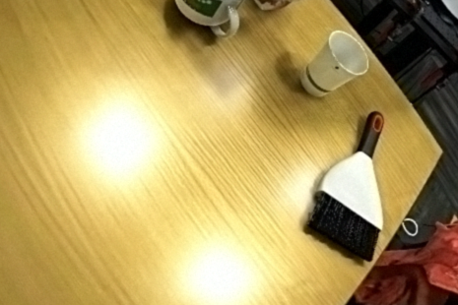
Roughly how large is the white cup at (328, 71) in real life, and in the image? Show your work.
Actual size ≈ 12.9 cm
Endpoints: (308, 92), (358, 42)
Apparent size = √((358 − 308)² + (92 − 42)²) = 71 px
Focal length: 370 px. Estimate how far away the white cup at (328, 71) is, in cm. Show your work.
Distance from the camera = focal length × actual size / apparent size = 370 × 12.9 / 71 = 67.2 cm
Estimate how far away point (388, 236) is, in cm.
60.3
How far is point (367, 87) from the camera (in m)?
0.76
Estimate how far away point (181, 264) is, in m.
0.44
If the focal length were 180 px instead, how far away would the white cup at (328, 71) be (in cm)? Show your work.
Distance from the camera = focal length × actual size / apparent size = 180 × 12.9 / 71 = 32.7 cm
